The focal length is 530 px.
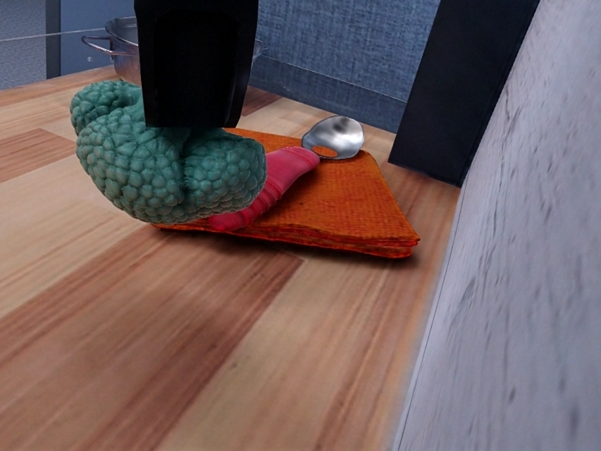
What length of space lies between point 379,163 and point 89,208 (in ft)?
0.576

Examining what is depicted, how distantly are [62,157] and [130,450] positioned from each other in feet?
0.517

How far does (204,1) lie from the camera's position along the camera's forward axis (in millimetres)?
103

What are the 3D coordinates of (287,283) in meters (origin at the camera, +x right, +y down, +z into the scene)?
(-0.005, 0.021, 0.193)

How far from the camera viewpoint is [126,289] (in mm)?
170

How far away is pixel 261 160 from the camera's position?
14.0cm

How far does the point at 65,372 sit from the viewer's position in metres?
0.137

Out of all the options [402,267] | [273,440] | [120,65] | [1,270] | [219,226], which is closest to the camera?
[273,440]

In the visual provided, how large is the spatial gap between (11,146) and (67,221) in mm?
69

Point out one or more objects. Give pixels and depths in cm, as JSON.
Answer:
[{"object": "green toy", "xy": [205, 186], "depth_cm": 13.1}, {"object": "spoon", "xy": [343, 136], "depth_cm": 30.0}]

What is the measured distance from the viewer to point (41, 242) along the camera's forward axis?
0.181m

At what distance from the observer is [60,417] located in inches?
4.94

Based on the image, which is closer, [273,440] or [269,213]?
[273,440]

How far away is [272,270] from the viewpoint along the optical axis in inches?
7.81

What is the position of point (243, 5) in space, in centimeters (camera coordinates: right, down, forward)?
(-1.1, -4.4, 10.5)

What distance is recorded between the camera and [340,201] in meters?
0.238

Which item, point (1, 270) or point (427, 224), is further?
point (427, 224)

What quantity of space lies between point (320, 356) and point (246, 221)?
0.063 metres
